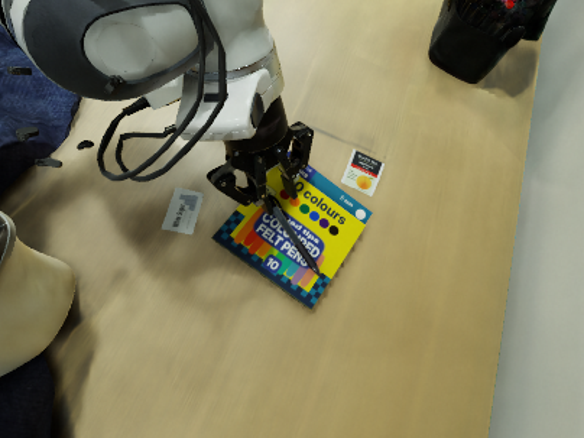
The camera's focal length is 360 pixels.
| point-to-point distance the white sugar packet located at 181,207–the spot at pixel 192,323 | 14.5 centimeters |
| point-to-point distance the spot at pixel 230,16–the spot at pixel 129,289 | 35.1 centimeters |
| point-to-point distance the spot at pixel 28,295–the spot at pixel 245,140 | 22.2 centimeters |
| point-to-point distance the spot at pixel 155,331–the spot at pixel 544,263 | 56.9 centimeters |
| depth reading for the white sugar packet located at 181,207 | 53.1 centimeters |
